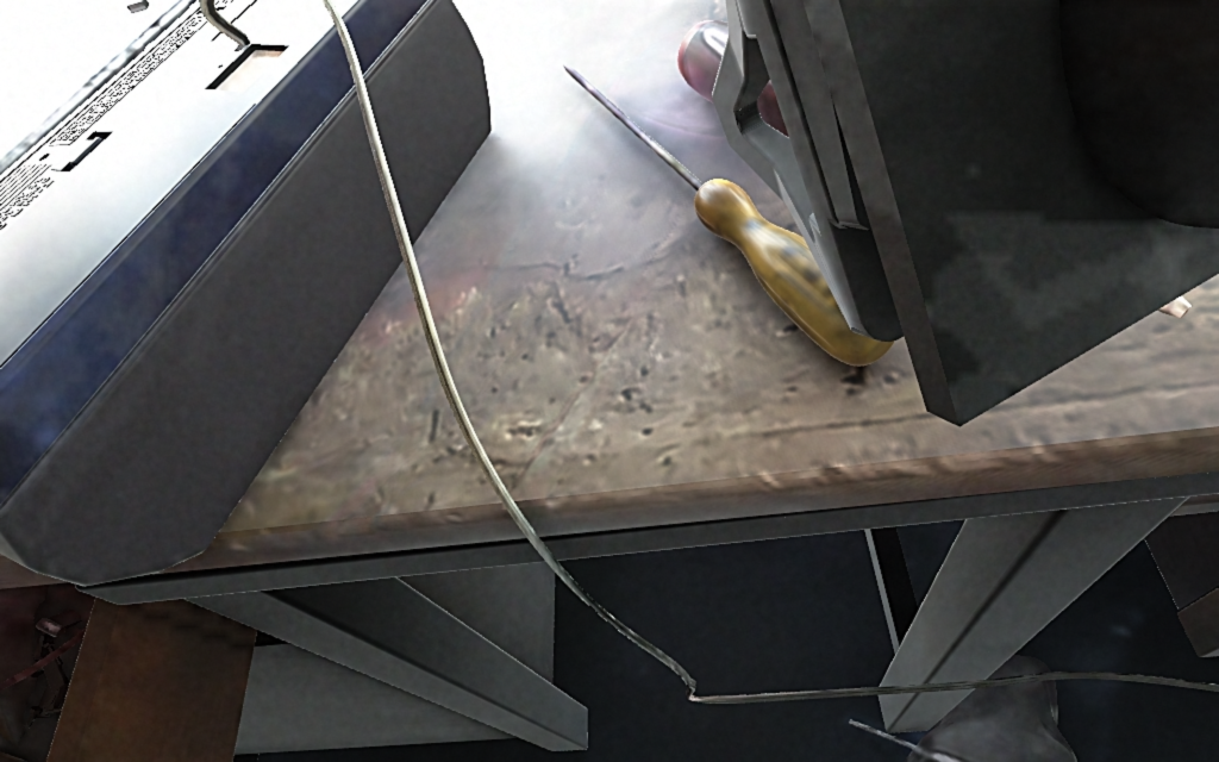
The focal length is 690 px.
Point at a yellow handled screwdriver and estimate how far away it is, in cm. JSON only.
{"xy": [795, 291], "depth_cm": 23.1}
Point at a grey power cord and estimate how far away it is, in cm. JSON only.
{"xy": [389, 195], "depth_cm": 21.4}
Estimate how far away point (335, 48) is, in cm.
26.2
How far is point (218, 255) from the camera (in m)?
0.234
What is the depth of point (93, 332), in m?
0.203
